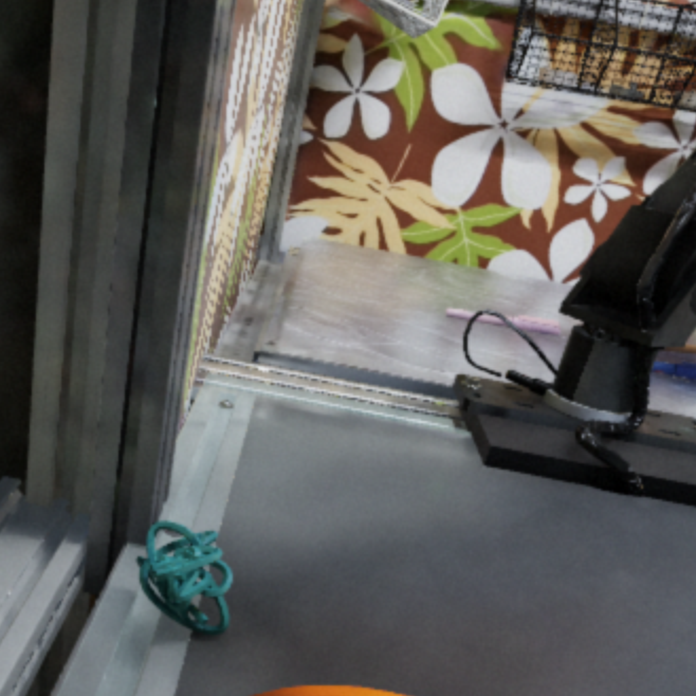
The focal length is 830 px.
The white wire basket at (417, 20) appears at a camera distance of one hundred eight centimetres.
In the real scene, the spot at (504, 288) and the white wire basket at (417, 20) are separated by forty centimetres, point to point.
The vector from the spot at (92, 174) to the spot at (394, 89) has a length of one hundred six centimetres.
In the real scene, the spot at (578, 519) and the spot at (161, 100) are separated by thirty-five centimetres, point to point.
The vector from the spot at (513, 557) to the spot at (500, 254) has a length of one hundred three centimetres.
